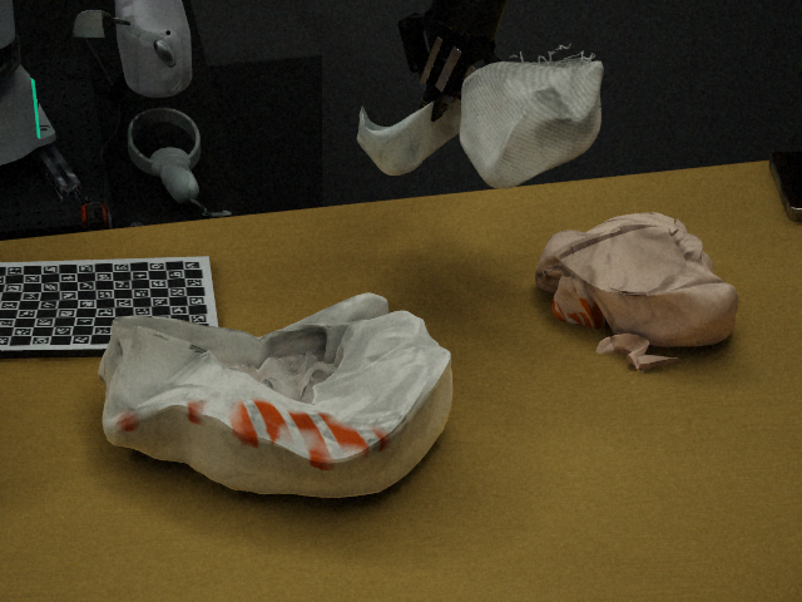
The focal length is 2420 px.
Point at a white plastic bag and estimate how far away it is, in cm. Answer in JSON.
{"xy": [249, 398], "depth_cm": 227.3}
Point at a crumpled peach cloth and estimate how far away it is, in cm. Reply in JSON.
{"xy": [643, 271], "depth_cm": 252.9}
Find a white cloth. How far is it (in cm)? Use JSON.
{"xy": [546, 131], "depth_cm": 244.1}
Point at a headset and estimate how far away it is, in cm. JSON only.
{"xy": [157, 49], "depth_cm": 286.5}
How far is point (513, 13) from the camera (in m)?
4.565
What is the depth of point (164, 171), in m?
2.949
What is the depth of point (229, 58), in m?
4.018
